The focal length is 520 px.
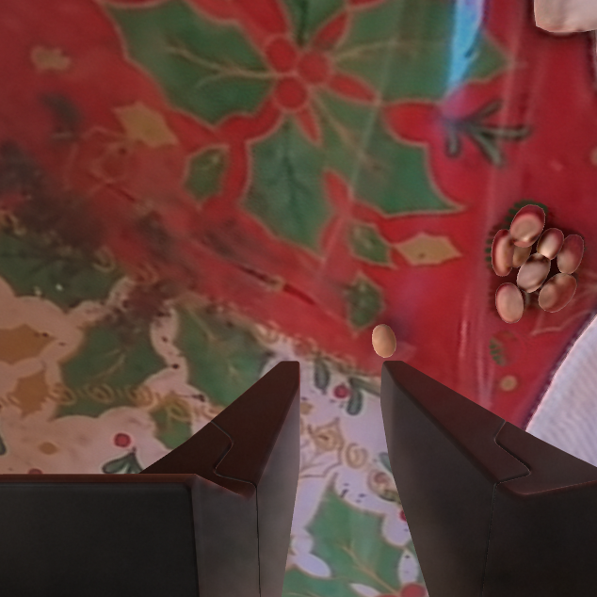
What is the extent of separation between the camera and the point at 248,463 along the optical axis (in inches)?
2.53

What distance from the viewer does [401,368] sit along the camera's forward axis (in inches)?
4.03

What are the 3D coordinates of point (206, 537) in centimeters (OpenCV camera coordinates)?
(-0.7, 1.8, 4.1)

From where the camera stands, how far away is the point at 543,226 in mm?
131

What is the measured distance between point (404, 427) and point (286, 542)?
1.06 inches

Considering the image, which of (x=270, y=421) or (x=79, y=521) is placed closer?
(x=79, y=521)

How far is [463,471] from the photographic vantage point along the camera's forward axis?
6.8 cm

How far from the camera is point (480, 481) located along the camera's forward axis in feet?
0.207

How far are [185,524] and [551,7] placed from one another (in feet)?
0.401

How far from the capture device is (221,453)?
0.220ft

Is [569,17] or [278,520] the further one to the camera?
[569,17]

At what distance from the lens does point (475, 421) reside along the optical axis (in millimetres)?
77

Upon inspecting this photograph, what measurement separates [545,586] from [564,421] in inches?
4.51

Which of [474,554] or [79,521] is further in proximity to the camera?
[474,554]

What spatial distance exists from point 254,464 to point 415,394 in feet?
0.115

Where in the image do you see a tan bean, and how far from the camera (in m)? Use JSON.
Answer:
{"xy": [384, 346], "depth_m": 0.143}

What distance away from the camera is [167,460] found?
0.065m

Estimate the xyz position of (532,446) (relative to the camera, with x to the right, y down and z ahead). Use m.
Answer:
(0.030, 0.019, 0.068)
